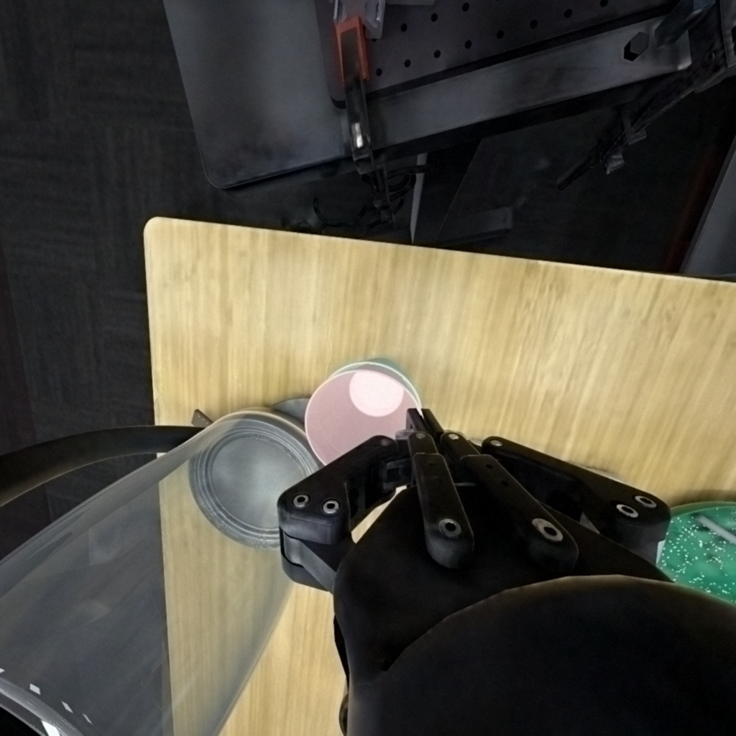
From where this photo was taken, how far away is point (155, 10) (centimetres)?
Roughly 87.0 cm.

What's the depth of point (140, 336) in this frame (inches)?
It's 45.2 in away.

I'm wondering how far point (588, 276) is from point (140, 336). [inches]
About 60.7 in.

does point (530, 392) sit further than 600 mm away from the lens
Nope

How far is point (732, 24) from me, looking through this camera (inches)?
6.6 in.

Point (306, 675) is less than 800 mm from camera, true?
Yep

